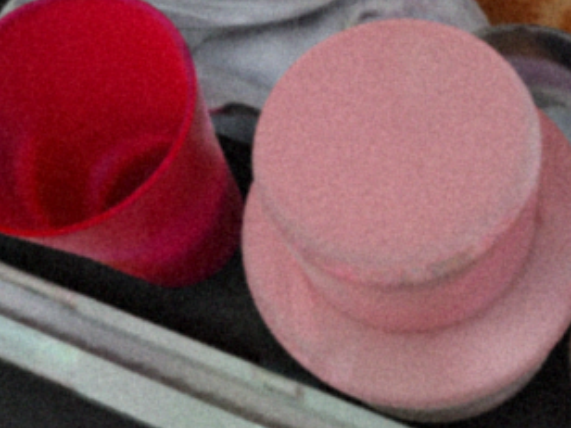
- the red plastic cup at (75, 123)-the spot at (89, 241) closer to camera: The spot at (89, 241)
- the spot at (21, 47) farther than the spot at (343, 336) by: 1.9 inches
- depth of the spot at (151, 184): 8.4 inches
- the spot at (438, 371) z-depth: 7.6 inches
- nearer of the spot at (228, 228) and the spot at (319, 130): The spot at (319, 130)
